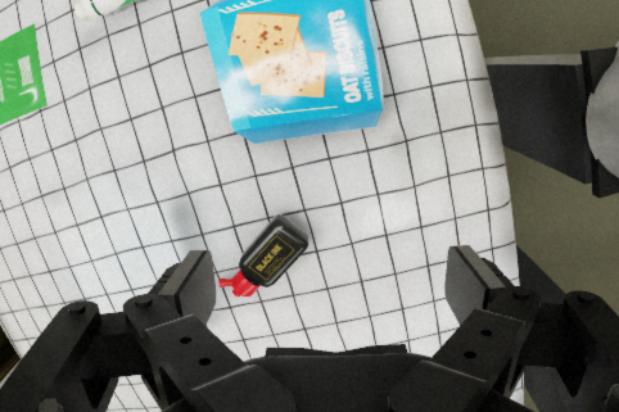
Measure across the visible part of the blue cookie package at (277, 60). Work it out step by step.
Real size ~ 14.2 cm
Edges: (217, 74), (376, 39)
Size in the image = sqrt((376 - 217)**2 + (74 - 39)**2) = 163 px
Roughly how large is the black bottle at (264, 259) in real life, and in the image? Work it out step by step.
Real size ~ 7.6 cm
Edges: (247, 279), (296, 226)
Size in the image = sqrt((296 - 247)**2 + (279 - 226)**2) = 72 px
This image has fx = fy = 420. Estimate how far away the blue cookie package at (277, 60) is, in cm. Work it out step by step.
Depth = focal length * real size / size in the image = 420 * 14.2 / 163 = 36.6 cm
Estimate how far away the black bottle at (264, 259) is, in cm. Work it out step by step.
Depth = focal length * real size / size in the image = 420 * 7.6 / 72 = 44.3 cm
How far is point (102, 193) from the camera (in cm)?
42.4
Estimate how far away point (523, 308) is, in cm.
9.7
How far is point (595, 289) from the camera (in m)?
1.29
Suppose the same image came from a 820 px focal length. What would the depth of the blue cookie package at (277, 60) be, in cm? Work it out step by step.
Depth = focal length * real size / size in the image = 820 * 14.2 / 163 = 71.4 cm
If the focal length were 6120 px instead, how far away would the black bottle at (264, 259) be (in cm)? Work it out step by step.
Depth = focal length * real size / size in the image = 6120 * 7.6 / 72 = 646.0 cm
